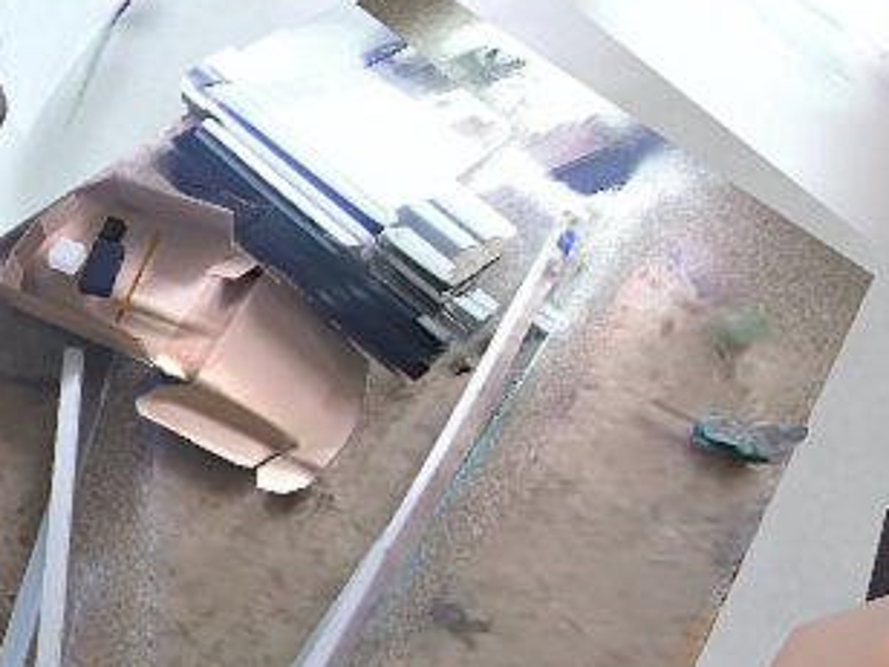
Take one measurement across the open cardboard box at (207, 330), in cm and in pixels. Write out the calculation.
Actual span ≈ 60.0 cm
Edge pixels: (56, 202), (343, 444)
Span in the image = sqrt((343 - 56)^2 + (444 - 202)^2) = 375 px
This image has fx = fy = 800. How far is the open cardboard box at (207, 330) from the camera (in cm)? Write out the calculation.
Depth = focal length * actual span / span in the image = 800 * 60.0 / 375 = 128.0 cm
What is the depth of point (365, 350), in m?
1.30
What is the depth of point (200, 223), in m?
1.32
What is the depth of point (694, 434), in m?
1.33
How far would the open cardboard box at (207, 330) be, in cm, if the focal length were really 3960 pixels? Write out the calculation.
Depth = focal length * actual span / span in the image = 3960 * 60.0 / 375 = 633.6 cm
